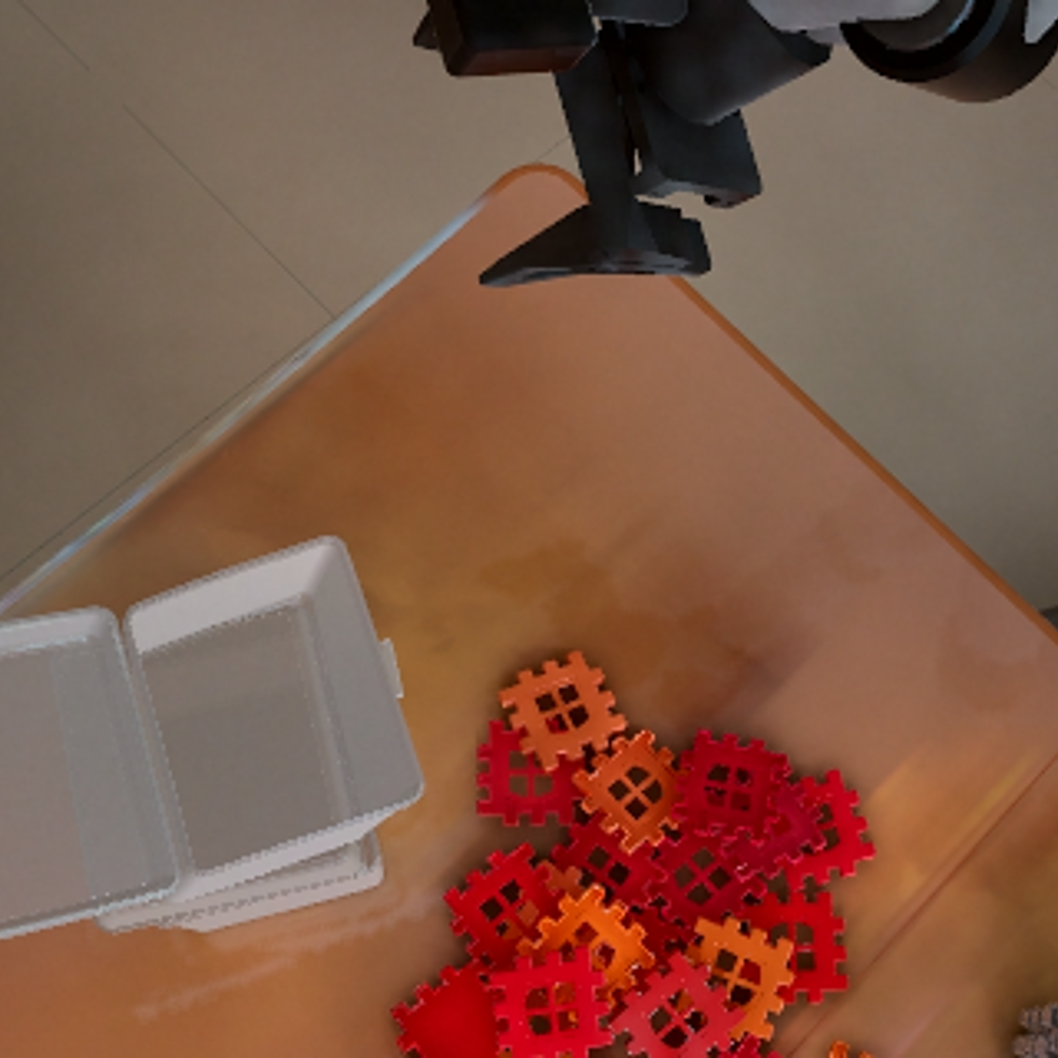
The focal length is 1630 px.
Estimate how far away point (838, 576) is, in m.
0.891
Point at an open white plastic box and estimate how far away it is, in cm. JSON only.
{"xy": [14, 791], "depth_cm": 63.9}
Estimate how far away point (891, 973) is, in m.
0.824
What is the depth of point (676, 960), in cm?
78.7
